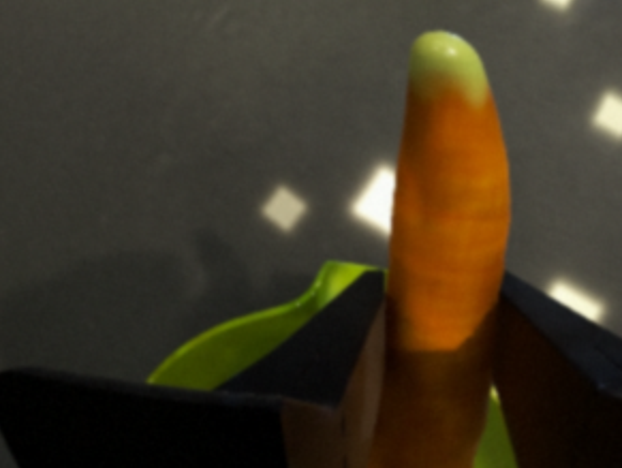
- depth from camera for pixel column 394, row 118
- Roughly 13.3 inches.
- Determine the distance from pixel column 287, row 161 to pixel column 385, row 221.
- Roughly 3.0 inches.
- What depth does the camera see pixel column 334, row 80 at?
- Roughly 13.9 inches.
